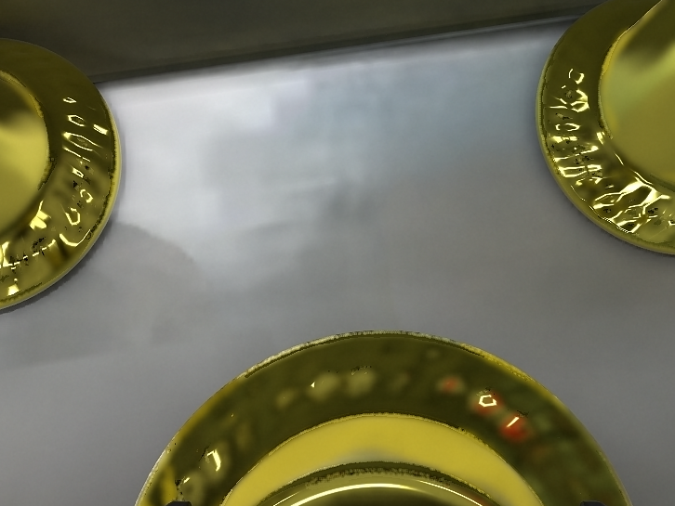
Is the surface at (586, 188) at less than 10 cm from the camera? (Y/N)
N.
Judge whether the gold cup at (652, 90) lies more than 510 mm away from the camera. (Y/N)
N.
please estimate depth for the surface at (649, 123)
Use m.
Estimated at 0.224 m.
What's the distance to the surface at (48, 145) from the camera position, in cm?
Looks like 25.3 cm.
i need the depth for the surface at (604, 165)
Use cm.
About 24.5 cm.
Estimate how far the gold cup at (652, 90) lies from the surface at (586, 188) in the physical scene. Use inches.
It comes to 1.7 in.
